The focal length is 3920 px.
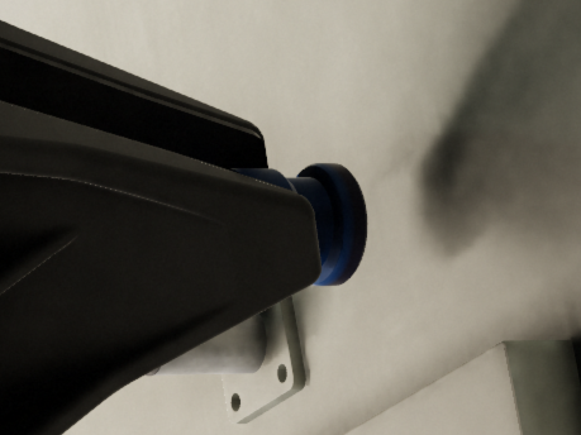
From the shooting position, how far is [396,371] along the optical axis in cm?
46.7

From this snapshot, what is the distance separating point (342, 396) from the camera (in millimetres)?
478

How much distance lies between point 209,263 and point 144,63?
0.088 m

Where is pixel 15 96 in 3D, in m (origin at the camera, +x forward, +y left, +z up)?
(0.435, 0.031, 0.013)

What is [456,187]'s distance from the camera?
1.496ft

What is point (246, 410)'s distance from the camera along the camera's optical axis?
49.5 centimetres

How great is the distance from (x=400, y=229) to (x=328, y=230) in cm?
1.7

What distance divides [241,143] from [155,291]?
2.4cm

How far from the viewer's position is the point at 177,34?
51.4 cm

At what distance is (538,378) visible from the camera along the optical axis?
43.1 cm

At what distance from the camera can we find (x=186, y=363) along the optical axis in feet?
1.593

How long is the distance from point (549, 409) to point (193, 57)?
0.325ft

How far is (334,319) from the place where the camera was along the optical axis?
480 millimetres

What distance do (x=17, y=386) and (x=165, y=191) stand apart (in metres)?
0.029

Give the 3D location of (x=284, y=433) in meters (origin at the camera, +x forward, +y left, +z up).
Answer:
(0.490, 0.001, -0.027)

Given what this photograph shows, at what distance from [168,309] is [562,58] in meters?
0.052

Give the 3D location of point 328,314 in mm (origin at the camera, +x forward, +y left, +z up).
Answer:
(481, -5, -12)

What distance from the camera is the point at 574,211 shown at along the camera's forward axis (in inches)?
17.13
